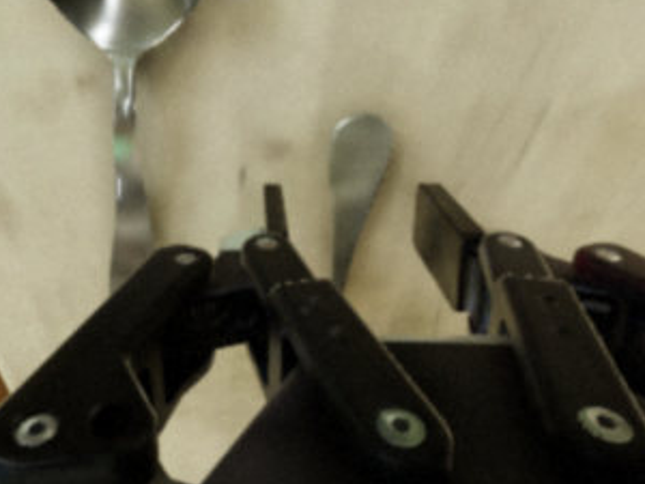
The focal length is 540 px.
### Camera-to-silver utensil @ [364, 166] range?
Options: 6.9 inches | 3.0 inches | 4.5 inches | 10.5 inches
6.9 inches

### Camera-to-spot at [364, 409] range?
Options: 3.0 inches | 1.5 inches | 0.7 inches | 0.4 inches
3.0 inches

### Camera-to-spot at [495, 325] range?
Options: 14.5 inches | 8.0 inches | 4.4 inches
4.4 inches

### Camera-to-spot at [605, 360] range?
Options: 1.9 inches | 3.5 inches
3.5 inches

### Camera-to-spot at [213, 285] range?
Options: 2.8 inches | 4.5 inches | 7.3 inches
4.5 inches

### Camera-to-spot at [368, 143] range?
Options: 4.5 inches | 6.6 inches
6.6 inches

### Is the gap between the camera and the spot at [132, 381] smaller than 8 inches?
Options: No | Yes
Yes

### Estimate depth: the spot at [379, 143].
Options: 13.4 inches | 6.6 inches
6.6 inches

